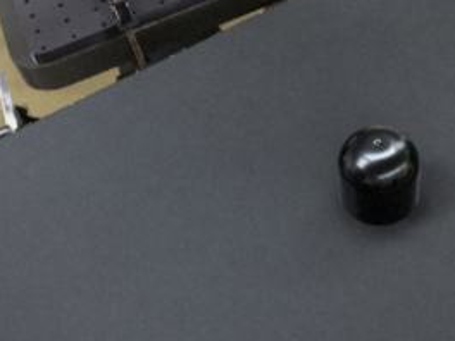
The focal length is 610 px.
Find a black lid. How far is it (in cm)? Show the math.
Pixel: (373, 161)
Endpoints: (379, 126), (379, 225)
Size in pixels = 225 - 126 = 99 px
Actual size ≈ 6.5 cm
Depth = focal length * actual size / size in pixels = 610 * 6.5 / 99 = 40.1 cm
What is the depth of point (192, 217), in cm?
42.6
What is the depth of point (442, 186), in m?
0.410
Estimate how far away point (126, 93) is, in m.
0.521
